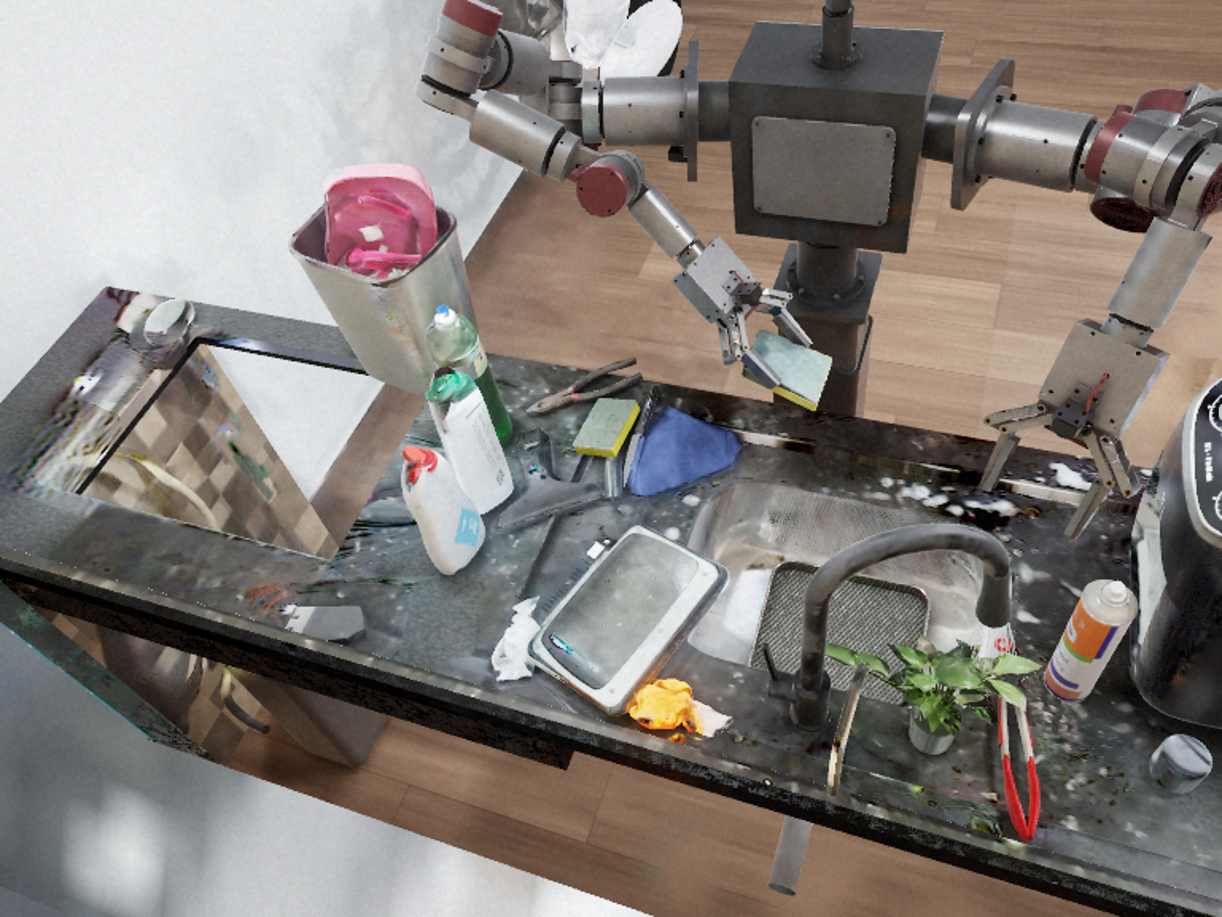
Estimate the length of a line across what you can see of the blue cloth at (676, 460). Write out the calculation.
Real span ≈ 12.6 cm
Edge pixels: (636, 444), (710, 474)
Span in the image = √((710 - 636)² + (474 - 444)²) = 80 px
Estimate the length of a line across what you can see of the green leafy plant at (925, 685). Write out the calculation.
Real span ≈ 12.2 cm
Edge pixels: (911, 740), (935, 648)
Span in the image = √((935 - 911)² + (740 - 648)²) = 95 px
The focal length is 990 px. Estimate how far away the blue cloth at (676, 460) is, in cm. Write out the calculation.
Distance from the camera = focal length × real span / span in the image = 990 × 12.6 / 80 = 155.9 cm
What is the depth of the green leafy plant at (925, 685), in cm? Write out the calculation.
Distance from the camera = focal length × real span / span in the image = 990 × 12.2 / 95 = 127.1 cm
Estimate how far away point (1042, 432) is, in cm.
260.8
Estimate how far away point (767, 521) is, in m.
1.593
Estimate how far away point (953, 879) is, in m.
1.977
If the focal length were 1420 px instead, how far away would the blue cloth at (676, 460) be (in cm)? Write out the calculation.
Distance from the camera = focal length × real span / span in the image = 1420 × 12.6 / 80 = 223.7 cm
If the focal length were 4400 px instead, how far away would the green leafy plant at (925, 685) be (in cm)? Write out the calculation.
Distance from the camera = focal length × real span / span in the image = 4400 × 12.2 / 95 = 565.1 cm
